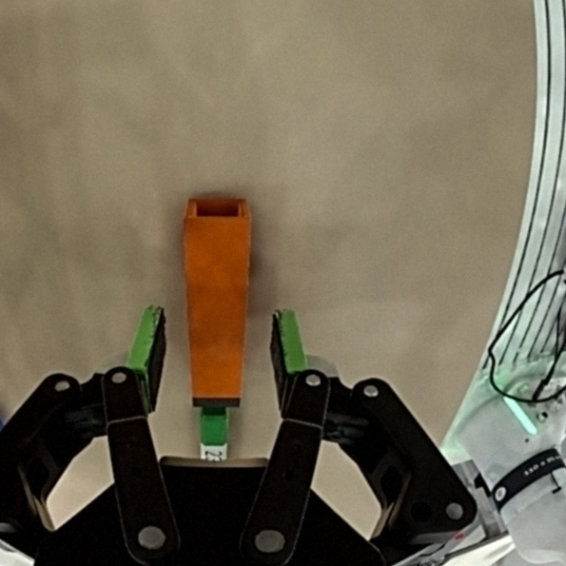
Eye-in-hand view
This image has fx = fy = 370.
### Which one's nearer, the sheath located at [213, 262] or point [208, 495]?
point [208, 495]

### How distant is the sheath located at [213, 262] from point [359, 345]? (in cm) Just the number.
10.4

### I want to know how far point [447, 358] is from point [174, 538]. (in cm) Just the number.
20.3

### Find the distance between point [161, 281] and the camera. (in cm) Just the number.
16.4

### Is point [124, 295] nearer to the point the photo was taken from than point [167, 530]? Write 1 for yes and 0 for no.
0

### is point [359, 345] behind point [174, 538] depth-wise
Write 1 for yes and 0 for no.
1

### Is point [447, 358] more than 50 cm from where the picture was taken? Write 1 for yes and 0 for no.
0

